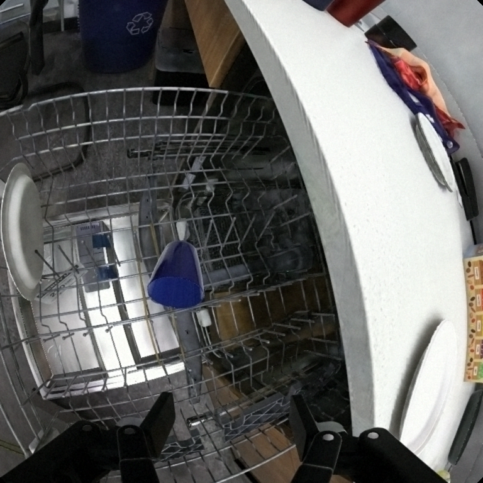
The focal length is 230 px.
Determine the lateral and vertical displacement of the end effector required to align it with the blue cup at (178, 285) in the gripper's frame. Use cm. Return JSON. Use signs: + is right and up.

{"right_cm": -9.2, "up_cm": 5.1}

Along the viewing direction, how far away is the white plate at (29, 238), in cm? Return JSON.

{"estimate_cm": 19.9}

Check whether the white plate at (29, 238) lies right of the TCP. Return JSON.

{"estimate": false}

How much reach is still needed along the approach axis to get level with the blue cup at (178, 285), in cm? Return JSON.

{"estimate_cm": 22.7}

